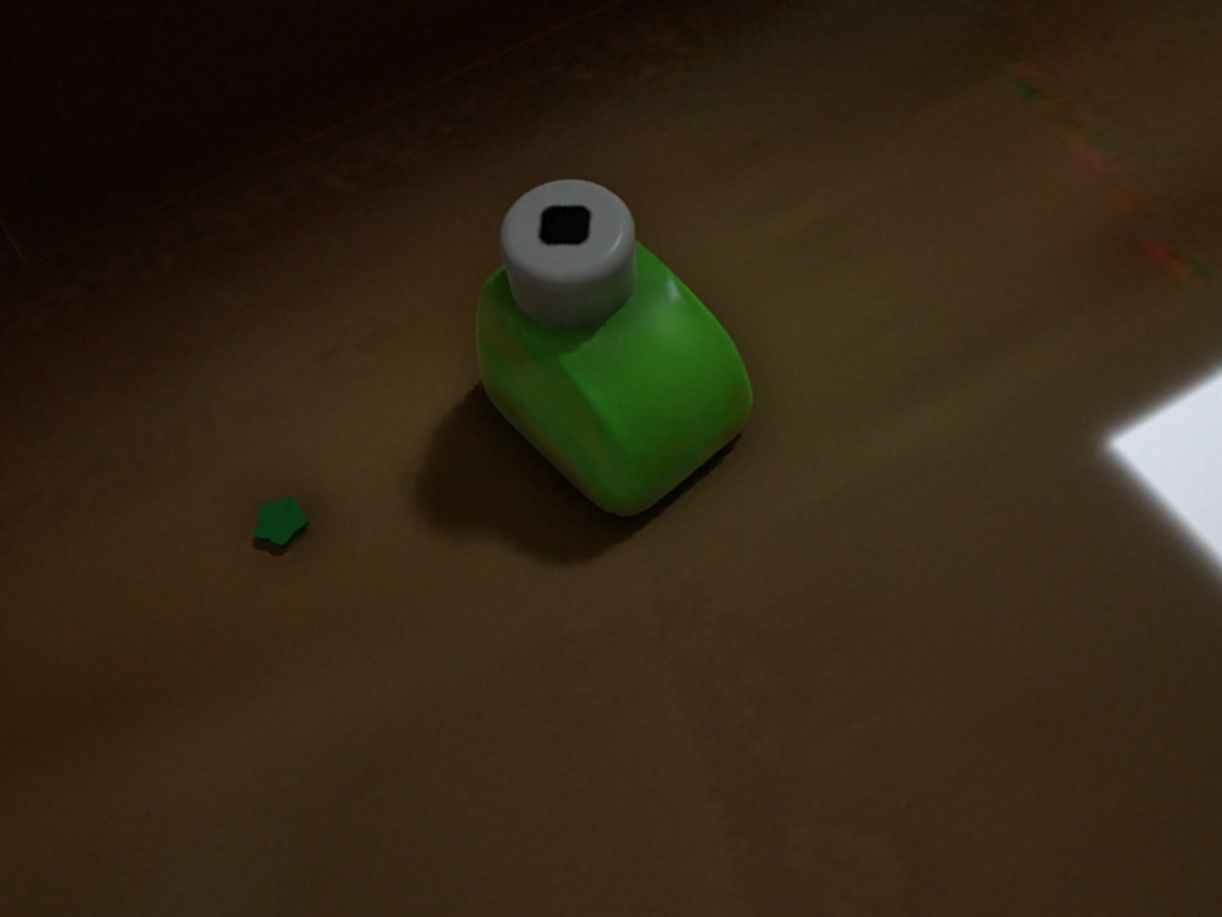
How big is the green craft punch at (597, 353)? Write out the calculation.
Real size ≈ 3.8 cm
Endpoints: (499, 229), (692, 471)
Size in pixels = √((692 - 499)² + (471 - 229)²) = 310 px
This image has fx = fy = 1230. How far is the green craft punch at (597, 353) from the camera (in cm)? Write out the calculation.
Depth = focal length × real size / size in pixels = 1230 × 3.8 / 310 = 15.1 cm
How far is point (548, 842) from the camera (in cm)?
13.7
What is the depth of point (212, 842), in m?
0.139
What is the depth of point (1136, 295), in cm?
16.6
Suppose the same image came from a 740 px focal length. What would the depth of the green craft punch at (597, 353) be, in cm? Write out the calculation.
Depth = focal length × real size / size in pixels = 740 × 3.8 / 310 = 9.1 cm
